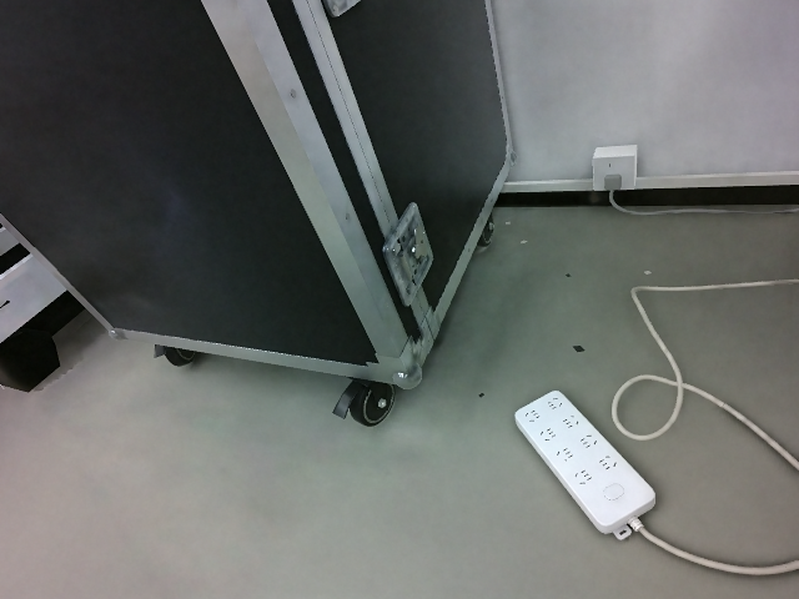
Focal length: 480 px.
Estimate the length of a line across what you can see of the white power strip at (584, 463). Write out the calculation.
Real size ≈ 9.5 cm
Edges: (563, 484), (608, 441)
Size in the image = √((608 − 563)² + (484 − 441)²) = 62 px
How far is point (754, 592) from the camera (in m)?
0.567
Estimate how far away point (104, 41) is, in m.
0.506
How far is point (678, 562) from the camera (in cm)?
61.0
